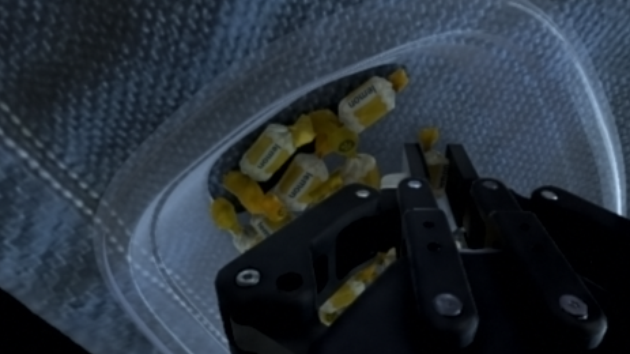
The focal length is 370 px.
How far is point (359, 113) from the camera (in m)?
0.149
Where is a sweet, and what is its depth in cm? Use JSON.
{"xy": [275, 142], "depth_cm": 15.0}
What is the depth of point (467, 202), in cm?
13.7
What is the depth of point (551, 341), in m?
0.076
